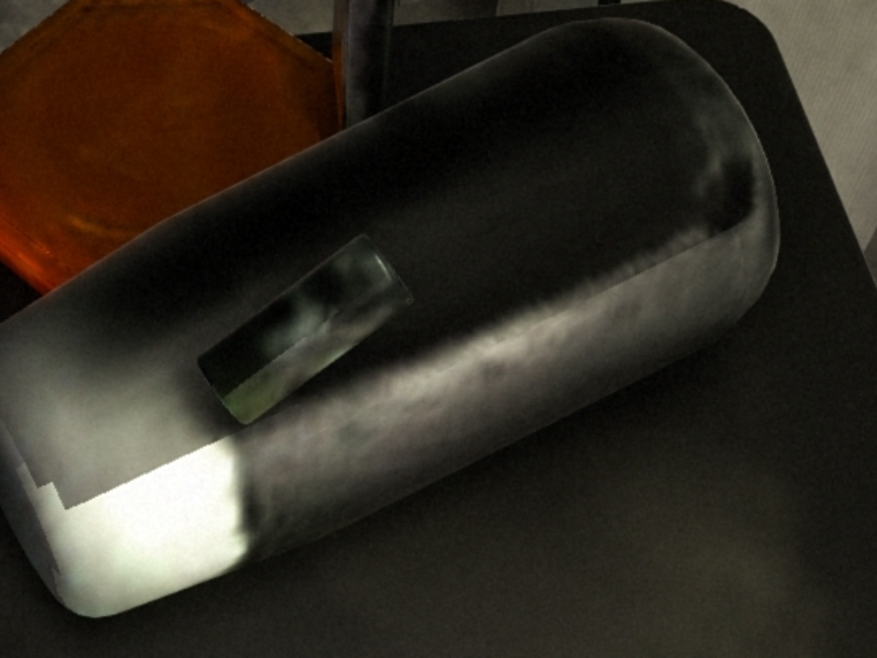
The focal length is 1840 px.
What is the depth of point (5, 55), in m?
0.313
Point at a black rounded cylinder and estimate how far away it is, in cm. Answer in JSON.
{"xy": [353, 334], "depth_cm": 20.8}
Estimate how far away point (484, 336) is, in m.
0.239
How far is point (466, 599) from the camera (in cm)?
26.2
